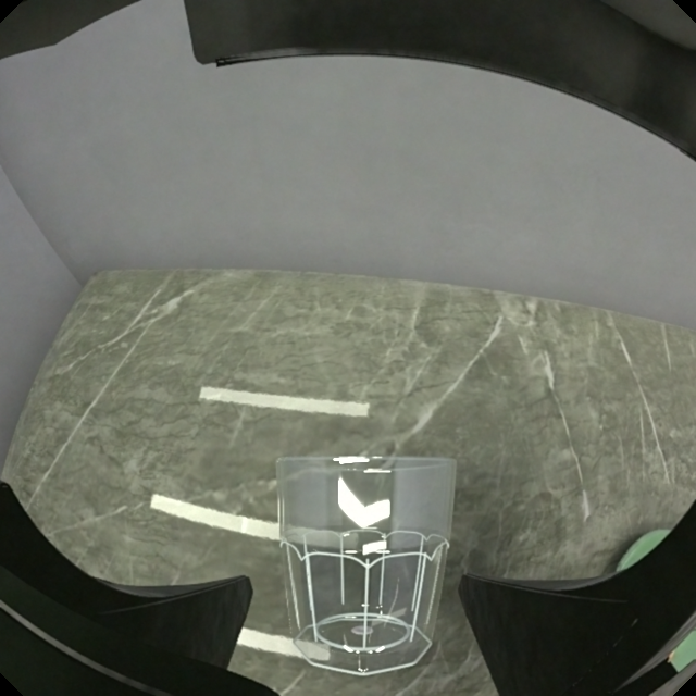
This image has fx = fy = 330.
How far apart, point to point, are the spot at x=208, y=253 and the clear glass at x=369, y=569 in centimeters? Spell it out.
Twenty-six centimetres.

How far apart, point to point, are the spot at x=578, y=291 and the spot at x=277, y=222 in centimeters? Spell it out.
Twenty-six centimetres.

How far apart, point to point, are the spot at x=679, y=228 and the spot at x=47, y=186 in centimeters? Spell it out.
Fifty-five centimetres.

